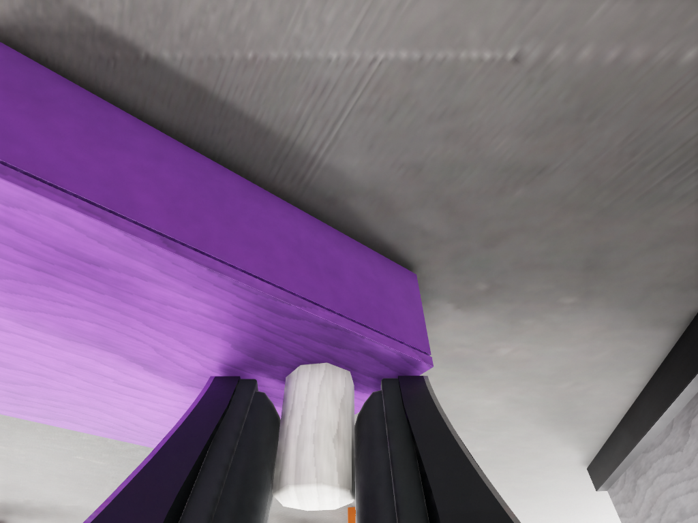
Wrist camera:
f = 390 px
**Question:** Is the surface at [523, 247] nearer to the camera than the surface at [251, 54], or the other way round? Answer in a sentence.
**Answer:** The surface at [251, 54] sits closer.

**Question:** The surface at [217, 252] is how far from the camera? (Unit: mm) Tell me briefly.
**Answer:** 74 millimetres or so.

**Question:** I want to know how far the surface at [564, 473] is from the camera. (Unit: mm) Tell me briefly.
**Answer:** 240 millimetres.

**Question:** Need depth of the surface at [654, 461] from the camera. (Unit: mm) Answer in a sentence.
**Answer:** The depth is 174 millimetres.

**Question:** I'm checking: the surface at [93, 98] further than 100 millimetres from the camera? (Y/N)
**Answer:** N

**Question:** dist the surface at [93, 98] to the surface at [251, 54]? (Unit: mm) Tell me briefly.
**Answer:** Straight line: 33 millimetres.

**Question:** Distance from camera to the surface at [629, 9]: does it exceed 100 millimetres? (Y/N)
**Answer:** N

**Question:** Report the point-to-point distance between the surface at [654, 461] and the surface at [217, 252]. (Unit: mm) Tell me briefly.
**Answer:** About 212 millimetres, straight-line.

